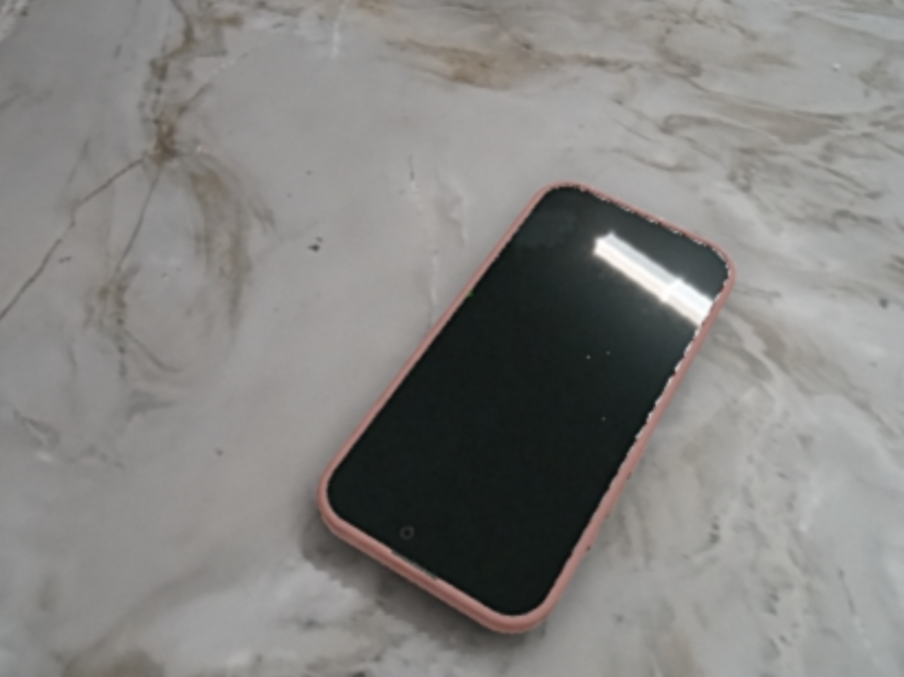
<question>The phone at [520, 425] width, in cm?</question>
<answer>7.0 cm</answer>
<question>Let me know the depth of the phone at [520, 425]. Report lengths in cm.</question>
<answer>23.6 cm</answer>
